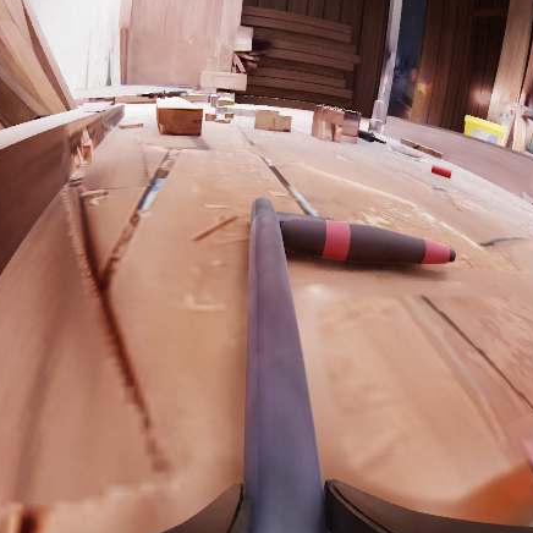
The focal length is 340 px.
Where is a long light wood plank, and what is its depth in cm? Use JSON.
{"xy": [172, 111], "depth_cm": 63.4}
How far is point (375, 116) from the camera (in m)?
1.294
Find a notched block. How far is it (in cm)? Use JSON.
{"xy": [334, 119], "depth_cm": 77.4}
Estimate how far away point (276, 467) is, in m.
0.067
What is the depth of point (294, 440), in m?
0.074
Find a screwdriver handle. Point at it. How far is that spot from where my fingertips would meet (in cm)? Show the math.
Where the fingertips would meet: at (283, 504), depth ≈ 6.8 cm
Screwdriver handle: at (313, 241), depth ≈ 22.1 cm
Ahead = object depth - fingertip depth = 22.1 - 6.8 = 15.3 cm
Right of the fingertips ≈ 3.2 cm
Down from the fingertips ≈ -7.7 cm
Distance = sqrt(ahead^2 + right^2 + down^2) = sqrt(15.3^2 + 3.2^2 + (-7.7)^2) = 17.4 cm
